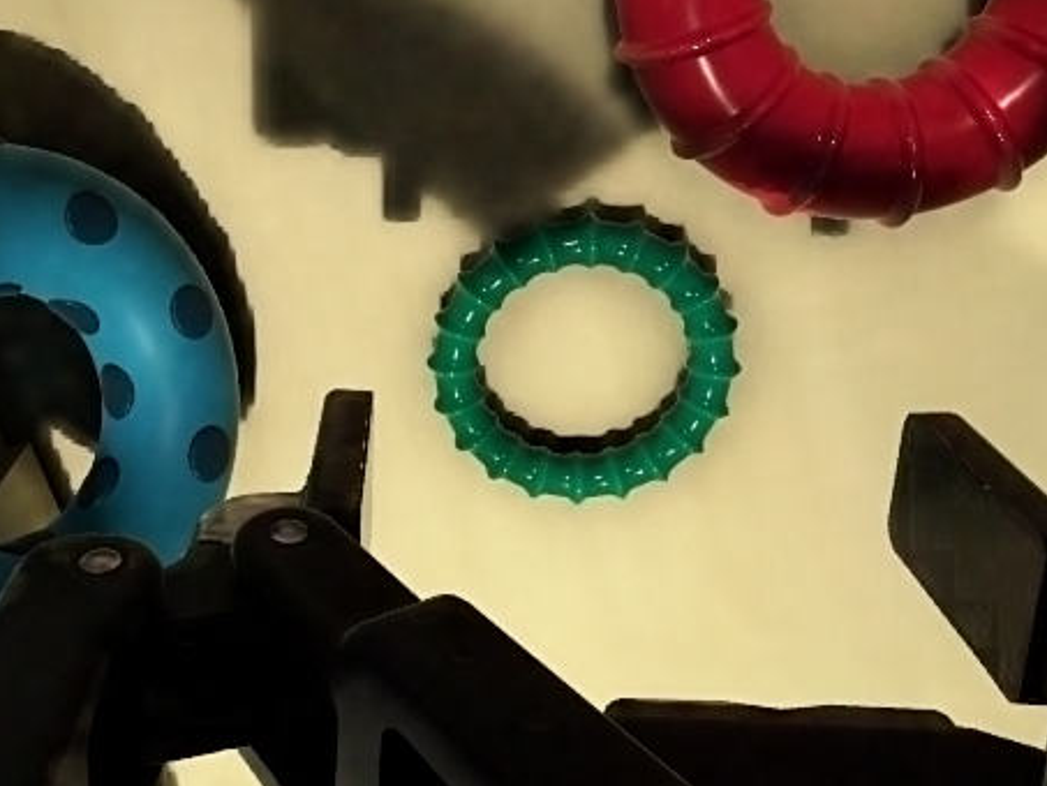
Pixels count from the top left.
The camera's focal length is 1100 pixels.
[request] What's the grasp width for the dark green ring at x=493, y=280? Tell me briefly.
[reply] 5.9 centimetres or so.
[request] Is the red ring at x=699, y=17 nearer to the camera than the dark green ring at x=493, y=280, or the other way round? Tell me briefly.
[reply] Should be the red ring.
